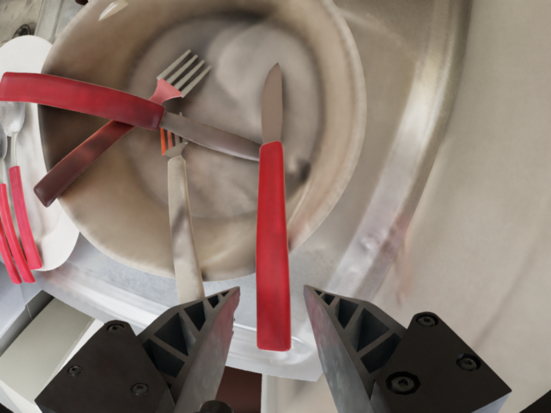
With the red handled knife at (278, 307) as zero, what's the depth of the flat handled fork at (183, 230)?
Approx. 0.027 meters.
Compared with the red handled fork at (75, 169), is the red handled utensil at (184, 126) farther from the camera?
Yes.
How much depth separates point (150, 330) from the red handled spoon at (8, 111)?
Approx. 0.095 meters.
